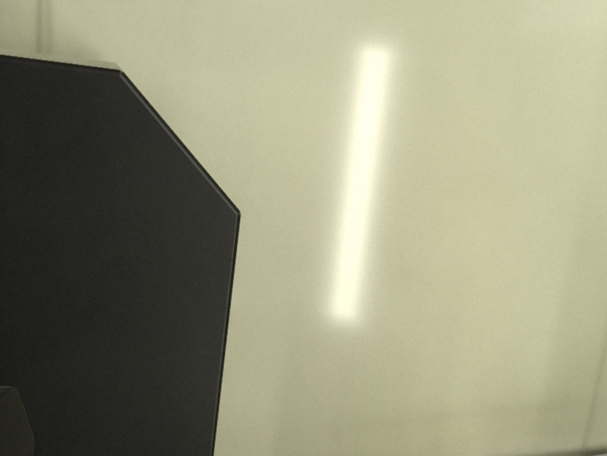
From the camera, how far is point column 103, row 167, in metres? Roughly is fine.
0.30 metres
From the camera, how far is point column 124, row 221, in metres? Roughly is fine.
0.31 metres
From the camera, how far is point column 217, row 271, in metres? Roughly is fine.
0.33 metres
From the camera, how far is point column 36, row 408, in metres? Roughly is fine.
0.32 metres
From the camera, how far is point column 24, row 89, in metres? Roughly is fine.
0.28 metres
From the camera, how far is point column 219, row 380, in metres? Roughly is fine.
0.34 metres
